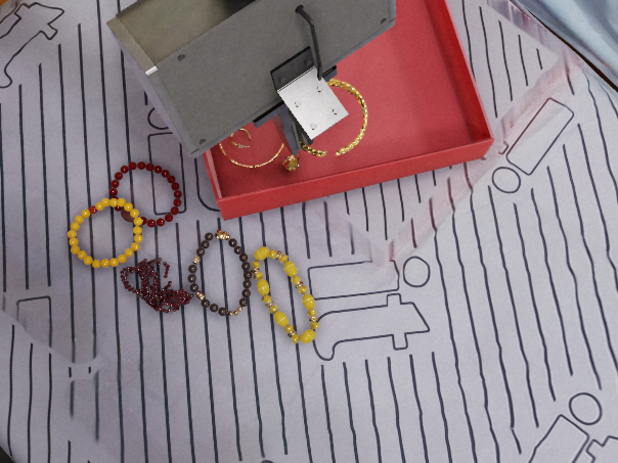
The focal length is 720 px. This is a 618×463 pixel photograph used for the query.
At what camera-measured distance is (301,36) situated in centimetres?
39.8

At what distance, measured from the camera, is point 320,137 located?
26.05 inches

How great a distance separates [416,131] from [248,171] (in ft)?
0.523

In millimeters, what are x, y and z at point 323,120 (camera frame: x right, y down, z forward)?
(9, -65, 421)

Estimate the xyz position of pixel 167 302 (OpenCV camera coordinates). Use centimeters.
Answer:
(-11.9, 5.9, 60.6)

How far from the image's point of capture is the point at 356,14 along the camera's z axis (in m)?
0.414

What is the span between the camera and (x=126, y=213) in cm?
63.7

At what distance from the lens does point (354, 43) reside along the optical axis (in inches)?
17.06

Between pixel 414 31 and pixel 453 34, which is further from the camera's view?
pixel 414 31

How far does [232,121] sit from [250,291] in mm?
234

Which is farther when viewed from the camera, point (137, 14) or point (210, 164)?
point (210, 164)

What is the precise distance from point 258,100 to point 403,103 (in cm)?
28.3

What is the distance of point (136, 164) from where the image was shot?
65.3cm

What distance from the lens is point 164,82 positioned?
0.361 metres

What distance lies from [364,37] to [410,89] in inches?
9.81

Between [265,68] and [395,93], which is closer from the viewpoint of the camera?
[265,68]

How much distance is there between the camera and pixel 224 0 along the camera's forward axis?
14.26 inches

